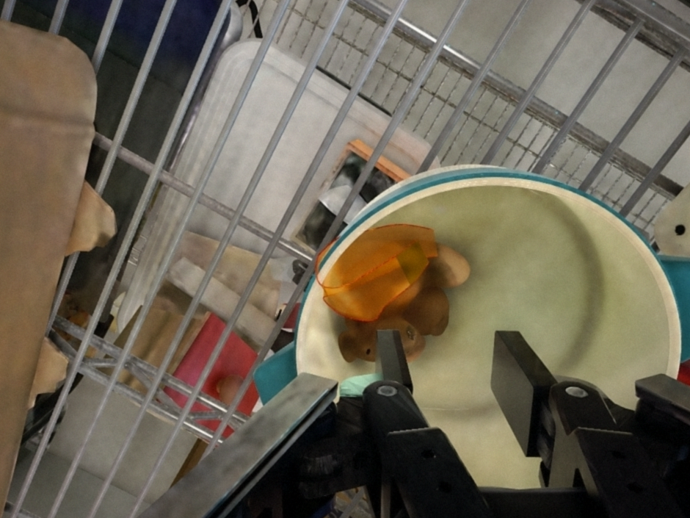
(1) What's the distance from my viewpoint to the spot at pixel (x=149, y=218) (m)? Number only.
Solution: 1.000
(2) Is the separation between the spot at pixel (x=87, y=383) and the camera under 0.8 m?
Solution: No
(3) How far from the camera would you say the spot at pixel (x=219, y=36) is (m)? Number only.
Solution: 0.567
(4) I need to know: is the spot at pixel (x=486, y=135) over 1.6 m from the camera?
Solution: No
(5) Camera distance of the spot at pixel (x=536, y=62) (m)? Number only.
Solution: 0.843
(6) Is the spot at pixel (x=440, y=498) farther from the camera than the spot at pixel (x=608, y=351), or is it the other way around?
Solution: spot at pixel (x=608, y=351)
